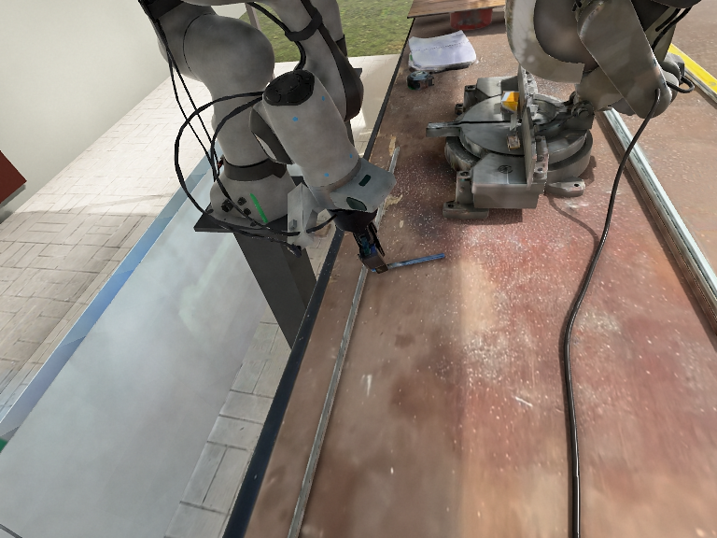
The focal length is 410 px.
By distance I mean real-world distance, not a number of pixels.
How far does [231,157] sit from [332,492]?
24.22 inches

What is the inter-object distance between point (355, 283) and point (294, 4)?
0.440m

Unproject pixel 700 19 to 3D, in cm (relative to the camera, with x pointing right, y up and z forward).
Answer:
(106.4, 77.6, 128.0)

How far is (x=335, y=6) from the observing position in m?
1.155

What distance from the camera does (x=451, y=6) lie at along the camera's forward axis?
1.473m

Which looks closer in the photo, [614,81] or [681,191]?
[614,81]

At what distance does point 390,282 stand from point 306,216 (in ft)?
0.708

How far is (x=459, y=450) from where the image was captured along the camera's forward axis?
0.538 m

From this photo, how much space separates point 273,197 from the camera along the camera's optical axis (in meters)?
0.868

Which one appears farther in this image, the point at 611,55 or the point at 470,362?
the point at 611,55

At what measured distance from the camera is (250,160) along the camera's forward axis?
80.3cm

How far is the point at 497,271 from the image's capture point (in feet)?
2.398

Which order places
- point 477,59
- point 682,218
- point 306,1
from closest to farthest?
point 306,1 < point 682,218 < point 477,59

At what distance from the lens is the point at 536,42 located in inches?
29.75

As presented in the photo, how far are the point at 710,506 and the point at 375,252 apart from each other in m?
0.503

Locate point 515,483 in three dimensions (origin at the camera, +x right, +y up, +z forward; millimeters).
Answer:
(192, -262, 503)

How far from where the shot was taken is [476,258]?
75.9cm
